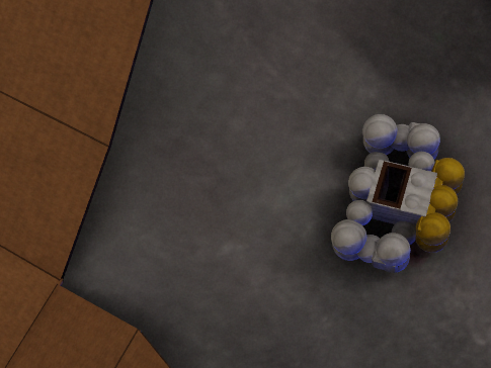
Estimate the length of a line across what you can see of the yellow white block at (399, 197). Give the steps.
Actual size ≈ 6.5 cm
Edge pixels: (380, 268), (421, 123)
Size in the image = √((421 - 380)² + (268 - 123)²) = 151 px
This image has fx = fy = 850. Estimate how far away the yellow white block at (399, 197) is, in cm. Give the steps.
Depth = focal length · actual size / size in the image = 850 · 6.5 / 151 = 36.6 cm
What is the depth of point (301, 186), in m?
0.39
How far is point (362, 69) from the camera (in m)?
0.41
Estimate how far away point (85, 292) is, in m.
0.39
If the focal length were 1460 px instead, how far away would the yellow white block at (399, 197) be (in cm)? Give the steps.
Depth = focal length · actual size / size in the image = 1460 · 6.5 / 151 = 62.8 cm
